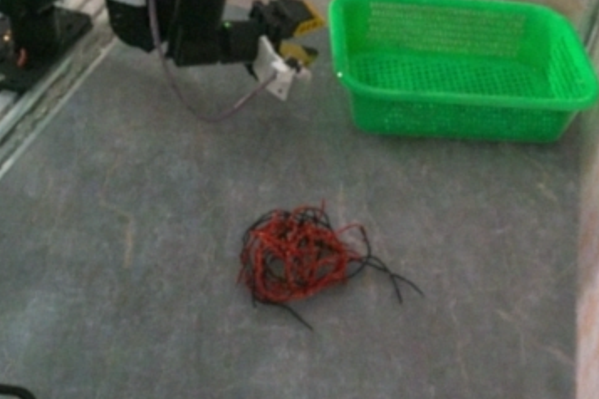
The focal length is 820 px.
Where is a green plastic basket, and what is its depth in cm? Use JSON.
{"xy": [395, 72], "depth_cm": 126.2}
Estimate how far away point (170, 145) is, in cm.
106.3
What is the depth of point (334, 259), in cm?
93.0
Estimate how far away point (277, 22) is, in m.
1.049
